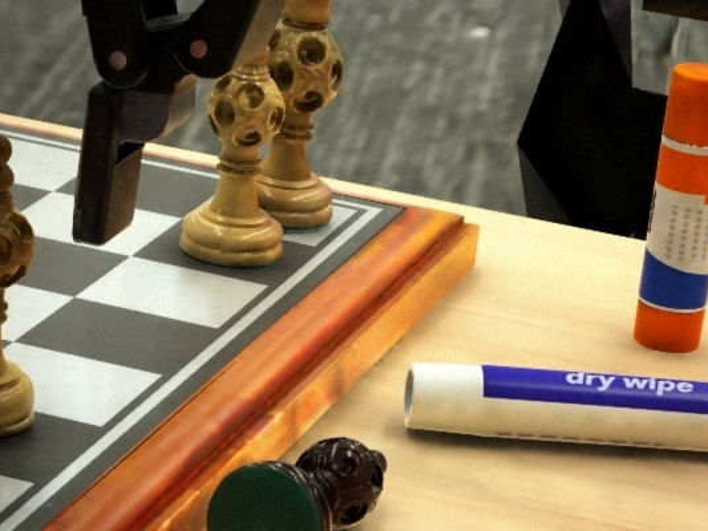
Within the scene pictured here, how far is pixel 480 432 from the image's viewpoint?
79.0cm

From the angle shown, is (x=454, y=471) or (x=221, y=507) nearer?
(x=221, y=507)

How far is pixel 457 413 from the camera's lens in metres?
0.79

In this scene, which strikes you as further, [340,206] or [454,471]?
[340,206]

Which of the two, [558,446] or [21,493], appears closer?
[21,493]

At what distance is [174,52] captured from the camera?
0.67m

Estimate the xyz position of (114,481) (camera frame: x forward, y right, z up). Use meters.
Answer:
(0.691, -0.053, -0.048)

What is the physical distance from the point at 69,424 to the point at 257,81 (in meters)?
0.15

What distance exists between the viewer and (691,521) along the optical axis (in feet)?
2.49

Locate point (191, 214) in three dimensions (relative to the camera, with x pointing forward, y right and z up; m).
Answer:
(0.846, -0.044, 0.014)

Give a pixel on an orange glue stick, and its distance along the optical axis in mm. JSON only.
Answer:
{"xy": [658, 319], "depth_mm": 871}

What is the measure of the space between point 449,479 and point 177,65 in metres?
0.15

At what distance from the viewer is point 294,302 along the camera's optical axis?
32.18 inches

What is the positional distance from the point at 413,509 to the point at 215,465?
0.176 ft

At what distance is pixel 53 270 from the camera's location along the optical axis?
82.0 centimetres

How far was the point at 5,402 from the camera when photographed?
0.70 m

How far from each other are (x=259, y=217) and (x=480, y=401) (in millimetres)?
95

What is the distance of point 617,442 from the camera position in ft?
2.61
